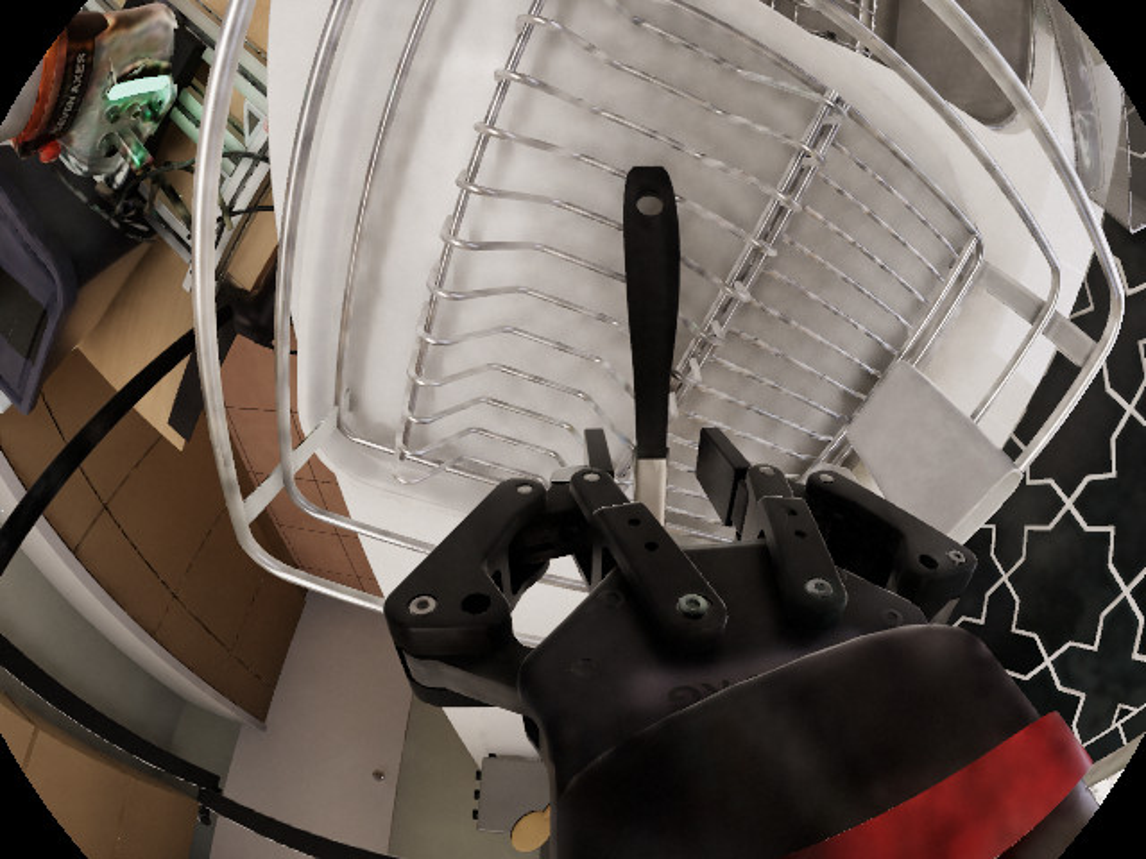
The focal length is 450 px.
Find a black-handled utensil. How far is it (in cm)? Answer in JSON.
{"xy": [659, 297], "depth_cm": 17.7}
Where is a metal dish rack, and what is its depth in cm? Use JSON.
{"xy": [212, 127], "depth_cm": 7.4}
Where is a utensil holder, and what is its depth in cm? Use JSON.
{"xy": [974, 478], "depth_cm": 15.3}
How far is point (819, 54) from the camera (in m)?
0.148
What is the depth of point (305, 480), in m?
1.609
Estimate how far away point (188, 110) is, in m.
0.252
